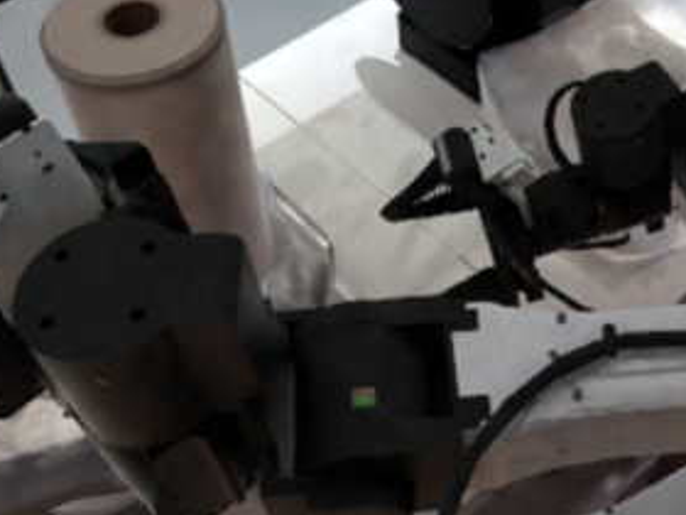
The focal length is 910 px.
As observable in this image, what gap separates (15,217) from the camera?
0.364 m

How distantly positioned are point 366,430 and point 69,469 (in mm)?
416

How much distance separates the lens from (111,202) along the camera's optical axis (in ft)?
1.557

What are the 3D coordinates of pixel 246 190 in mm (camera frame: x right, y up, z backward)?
(-71, 50, -688)

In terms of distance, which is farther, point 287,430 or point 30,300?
point 287,430

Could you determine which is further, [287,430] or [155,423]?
[287,430]

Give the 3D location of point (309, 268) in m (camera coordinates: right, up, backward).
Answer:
(-0.027, -0.009, -0.779)

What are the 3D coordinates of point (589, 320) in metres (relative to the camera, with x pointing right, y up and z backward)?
(0.098, -0.025, -0.355)

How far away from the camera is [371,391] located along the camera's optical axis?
342mm

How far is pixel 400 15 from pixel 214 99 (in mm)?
585

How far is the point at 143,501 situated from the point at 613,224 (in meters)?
0.403

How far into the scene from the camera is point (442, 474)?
0.344 m

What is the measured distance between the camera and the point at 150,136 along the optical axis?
0.596 meters

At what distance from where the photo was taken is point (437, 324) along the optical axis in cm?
36.0

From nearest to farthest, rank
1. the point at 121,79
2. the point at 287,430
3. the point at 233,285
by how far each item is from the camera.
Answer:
the point at 233,285 < the point at 287,430 < the point at 121,79

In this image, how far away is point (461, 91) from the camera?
1115 mm

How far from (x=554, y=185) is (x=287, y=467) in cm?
35.4

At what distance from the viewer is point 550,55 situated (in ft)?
3.487

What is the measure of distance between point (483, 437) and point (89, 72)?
357mm

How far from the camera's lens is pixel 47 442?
2.289 feet

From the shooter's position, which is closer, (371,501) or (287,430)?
(371,501)

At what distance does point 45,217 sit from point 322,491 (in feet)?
0.498

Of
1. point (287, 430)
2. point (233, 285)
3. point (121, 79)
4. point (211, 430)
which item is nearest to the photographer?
point (233, 285)
